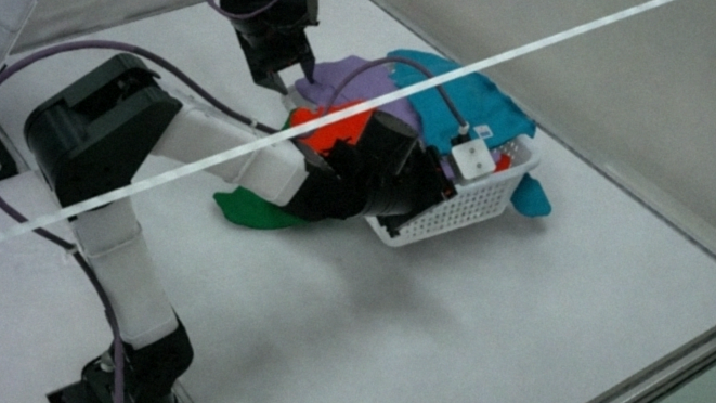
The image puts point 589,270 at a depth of one hundred thirty-four centimetres.
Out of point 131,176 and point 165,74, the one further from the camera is point 165,74.
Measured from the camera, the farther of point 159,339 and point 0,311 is point 0,311.
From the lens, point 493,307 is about one hundred twenty-nine centimetres away.
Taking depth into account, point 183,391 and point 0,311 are twenty-seven centimetres apart.
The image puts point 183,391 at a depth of one hundred twenty centimetres.
